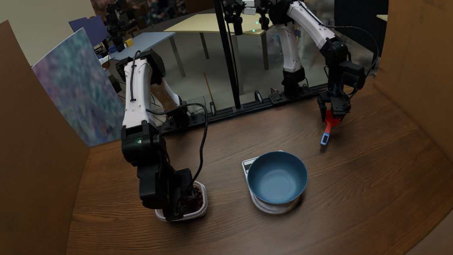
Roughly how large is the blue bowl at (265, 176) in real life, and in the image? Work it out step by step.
True size ≈ 16.5 cm
Edges: (256, 198), (297, 157)
Apparent size = √((297 − 256)² + (198 − 157)²) = 58 px
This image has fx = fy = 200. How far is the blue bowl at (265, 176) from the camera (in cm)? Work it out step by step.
Depth = focal length × true size ÷ apparent size = 200 × 16.5 ÷ 58 = 56.9 cm
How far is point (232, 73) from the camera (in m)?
0.76
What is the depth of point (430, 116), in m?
0.52
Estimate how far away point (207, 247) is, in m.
0.49
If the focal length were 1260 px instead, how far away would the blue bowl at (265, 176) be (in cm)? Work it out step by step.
Depth = focal length × true size ÷ apparent size = 1260 × 16.5 ÷ 58 = 358.4 cm
